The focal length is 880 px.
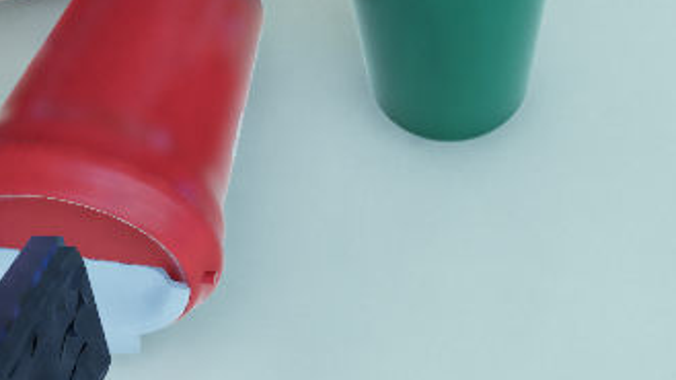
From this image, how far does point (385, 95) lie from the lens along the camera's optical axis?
34.4 centimetres

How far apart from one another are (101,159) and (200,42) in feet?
0.228

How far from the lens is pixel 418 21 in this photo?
0.944 feet

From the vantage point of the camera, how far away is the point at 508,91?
33.1 cm

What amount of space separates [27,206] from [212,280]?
5.7 centimetres

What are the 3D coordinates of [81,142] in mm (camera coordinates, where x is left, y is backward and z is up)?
(72, -263, 14)

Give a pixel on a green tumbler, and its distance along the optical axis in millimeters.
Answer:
(459, 35), 291 millimeters

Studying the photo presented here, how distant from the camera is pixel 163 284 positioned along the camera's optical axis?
0.290 meters

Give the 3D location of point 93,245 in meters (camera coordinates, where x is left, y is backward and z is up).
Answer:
(0.074, -0.284, -0.017)

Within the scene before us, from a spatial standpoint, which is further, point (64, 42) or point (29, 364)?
point (64, 42)

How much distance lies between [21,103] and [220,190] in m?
0.065

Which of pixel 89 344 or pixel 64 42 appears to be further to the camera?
pixel 64 42

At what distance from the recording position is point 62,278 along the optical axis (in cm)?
11.8

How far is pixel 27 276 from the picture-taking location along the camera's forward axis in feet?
0.382

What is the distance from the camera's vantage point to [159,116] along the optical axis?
11.13 inches

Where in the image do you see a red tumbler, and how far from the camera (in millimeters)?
(165,7), 312 millimeters

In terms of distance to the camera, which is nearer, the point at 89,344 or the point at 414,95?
the point at 89,344

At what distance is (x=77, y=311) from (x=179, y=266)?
0.154m

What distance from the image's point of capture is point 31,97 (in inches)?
11.13
